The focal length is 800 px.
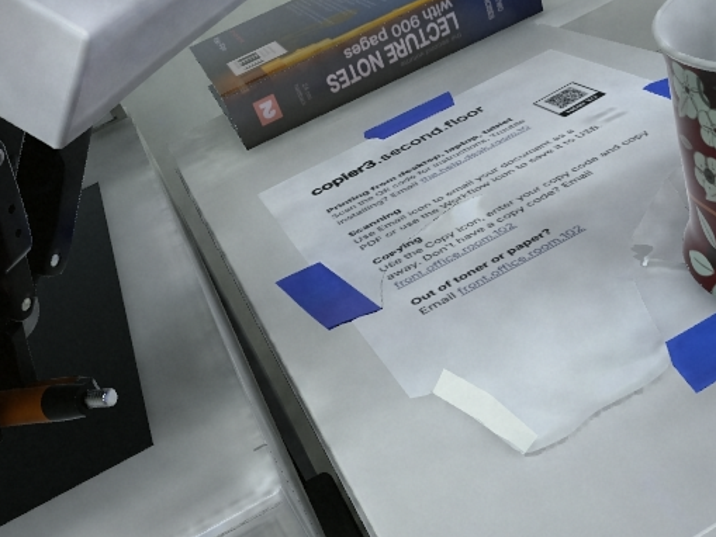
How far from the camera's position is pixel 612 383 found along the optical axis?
0.869 feet

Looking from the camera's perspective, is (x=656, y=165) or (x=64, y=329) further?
(x=64, y=329)

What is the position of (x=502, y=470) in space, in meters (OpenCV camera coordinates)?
(0.046, 0.064, 0.254)

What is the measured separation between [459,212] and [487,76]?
166 millimetres

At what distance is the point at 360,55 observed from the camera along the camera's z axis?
0.552 m

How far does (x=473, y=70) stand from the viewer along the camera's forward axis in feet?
1.757

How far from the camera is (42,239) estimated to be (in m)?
0.266

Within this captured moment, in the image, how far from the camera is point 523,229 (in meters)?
0.360

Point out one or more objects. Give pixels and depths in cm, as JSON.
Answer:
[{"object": "pen", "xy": [47, 398], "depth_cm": 25.3}, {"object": "thick blue book", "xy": [287, 63], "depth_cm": 55.0}, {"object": "white paper sheet", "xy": [557, 172], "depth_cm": 39.0}]

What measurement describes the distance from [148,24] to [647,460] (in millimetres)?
190

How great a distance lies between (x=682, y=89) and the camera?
0.810ft

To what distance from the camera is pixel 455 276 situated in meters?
0.349

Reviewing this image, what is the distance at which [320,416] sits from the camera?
304mm

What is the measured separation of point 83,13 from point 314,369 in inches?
9.18

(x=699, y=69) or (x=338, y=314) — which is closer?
(x=699, y=69)

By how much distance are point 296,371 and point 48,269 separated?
0.110 m

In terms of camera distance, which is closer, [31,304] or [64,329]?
[31,304]

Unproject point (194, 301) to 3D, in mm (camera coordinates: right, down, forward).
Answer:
(-77, 16, 376)
